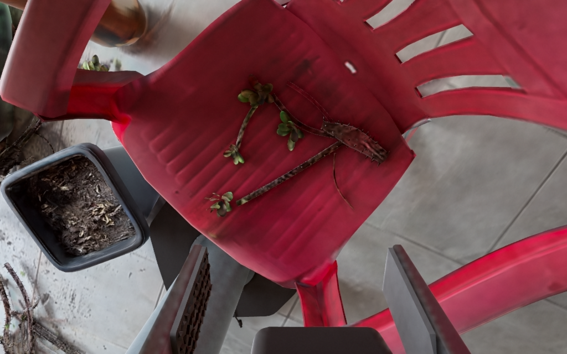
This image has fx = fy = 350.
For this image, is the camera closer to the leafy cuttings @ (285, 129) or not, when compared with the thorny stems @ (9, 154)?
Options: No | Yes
Yes
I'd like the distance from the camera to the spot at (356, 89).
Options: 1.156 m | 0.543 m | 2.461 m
0.543 m
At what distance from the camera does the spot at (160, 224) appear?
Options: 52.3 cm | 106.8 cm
106.8 cm
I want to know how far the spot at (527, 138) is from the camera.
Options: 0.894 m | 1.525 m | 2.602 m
0.894 m
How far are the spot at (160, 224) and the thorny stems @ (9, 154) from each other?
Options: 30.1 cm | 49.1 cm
49.1 cm
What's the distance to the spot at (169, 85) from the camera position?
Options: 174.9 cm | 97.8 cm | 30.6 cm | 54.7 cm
54.7 cm
